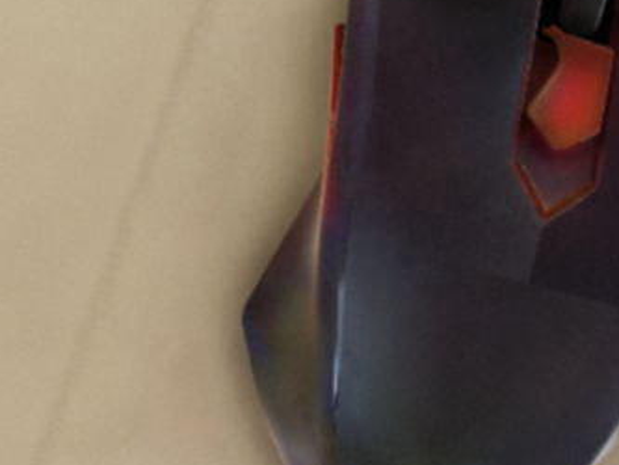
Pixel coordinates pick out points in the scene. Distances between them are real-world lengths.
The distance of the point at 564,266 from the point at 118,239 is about 3.0 in.
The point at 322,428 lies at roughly 7.8 in from the camera.
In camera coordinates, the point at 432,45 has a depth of 7.5 in.
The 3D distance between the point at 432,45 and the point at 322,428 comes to 2.4 in.
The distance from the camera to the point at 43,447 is 8.7 in.
